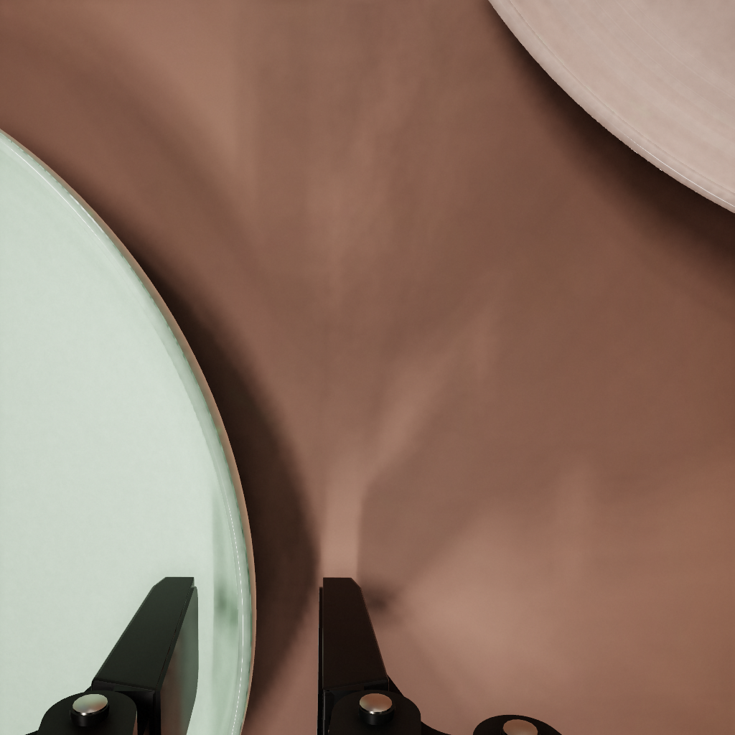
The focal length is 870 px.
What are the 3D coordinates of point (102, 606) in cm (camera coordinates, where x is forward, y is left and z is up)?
(18.7, 5.7, -5.1)

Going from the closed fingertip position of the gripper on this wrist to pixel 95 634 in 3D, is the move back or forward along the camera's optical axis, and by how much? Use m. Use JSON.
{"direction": "forward", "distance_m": 0.027}

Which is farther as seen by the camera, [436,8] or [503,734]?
[436,8]

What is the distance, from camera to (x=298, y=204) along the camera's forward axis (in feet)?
0.538

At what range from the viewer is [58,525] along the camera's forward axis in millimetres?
186

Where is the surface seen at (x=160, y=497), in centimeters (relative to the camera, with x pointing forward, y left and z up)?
(17.8, 4.2, -2.7)

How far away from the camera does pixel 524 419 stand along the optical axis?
6.32 inches

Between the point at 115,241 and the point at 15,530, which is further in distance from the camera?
the point at 15,530

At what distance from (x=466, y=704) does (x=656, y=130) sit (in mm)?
115

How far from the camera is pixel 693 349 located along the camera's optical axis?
0.495 ft

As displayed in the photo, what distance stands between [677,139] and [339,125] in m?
0.061

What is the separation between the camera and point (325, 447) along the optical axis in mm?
172

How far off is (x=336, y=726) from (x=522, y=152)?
9.8 cm

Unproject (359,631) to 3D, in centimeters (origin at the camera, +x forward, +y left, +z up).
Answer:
(14.1, 0.1, -4.3)

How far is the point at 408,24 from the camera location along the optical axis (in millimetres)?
153

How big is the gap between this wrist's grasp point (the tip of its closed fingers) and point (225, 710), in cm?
2.1

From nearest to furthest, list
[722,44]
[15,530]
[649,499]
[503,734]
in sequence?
[503,734], [722,44], [649,499], [15,530]

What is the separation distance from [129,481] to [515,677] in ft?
0.286

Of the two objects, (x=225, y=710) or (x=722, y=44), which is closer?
(x=722, y=44)

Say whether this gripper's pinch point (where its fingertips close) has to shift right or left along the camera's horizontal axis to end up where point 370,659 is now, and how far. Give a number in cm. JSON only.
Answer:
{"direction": "right", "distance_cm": 2.1}

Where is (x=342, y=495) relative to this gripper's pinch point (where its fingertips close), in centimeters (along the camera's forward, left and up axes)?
(1.1, -1.5, 2.4)

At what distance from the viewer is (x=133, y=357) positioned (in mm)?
172

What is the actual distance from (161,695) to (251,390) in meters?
0.065

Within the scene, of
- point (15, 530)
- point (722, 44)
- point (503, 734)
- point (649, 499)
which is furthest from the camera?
point (15, 530)

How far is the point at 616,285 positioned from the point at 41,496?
12.5 cm

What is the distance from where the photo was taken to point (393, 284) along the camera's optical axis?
0.162 m

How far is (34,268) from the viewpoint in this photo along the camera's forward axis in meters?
0.175
